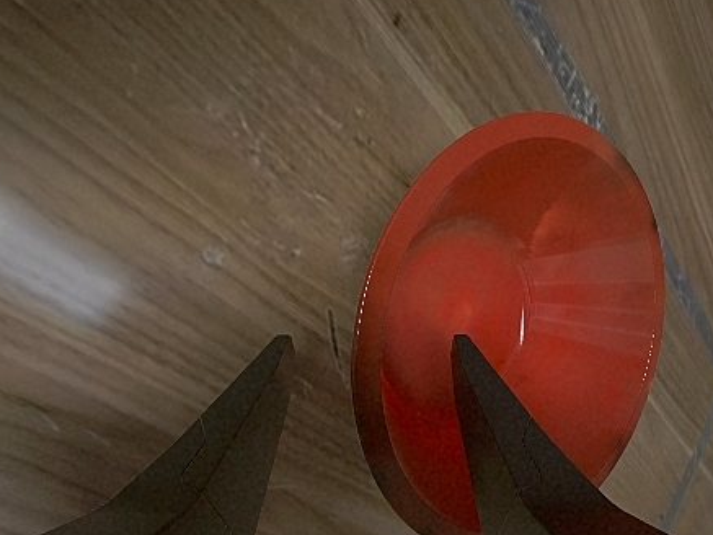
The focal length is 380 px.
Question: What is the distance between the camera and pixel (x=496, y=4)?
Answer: Close to 7.6 inches.

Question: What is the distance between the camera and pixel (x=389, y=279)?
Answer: Close to 4.1 inches.

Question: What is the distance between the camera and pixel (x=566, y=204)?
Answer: Close to 6.5 inches.

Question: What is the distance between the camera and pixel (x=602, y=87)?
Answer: Close to 9.1 inches.

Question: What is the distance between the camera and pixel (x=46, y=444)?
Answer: Close to 5.0 inches.

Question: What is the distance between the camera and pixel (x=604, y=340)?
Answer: Close to 7.0 inches.

